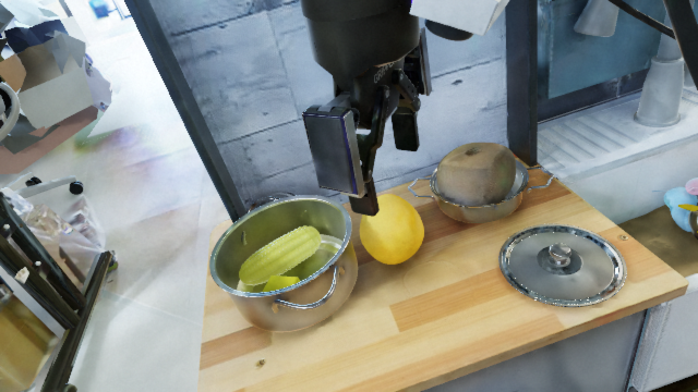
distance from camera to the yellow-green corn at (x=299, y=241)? 42.4 cm
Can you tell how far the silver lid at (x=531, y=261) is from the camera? 37.0 cm
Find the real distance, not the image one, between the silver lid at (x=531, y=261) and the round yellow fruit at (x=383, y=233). 13.3 cm
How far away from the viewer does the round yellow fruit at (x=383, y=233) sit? 38.0 cm
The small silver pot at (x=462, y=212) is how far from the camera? 42.4 cm
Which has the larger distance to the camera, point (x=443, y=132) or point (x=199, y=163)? point (x=199, y=163)
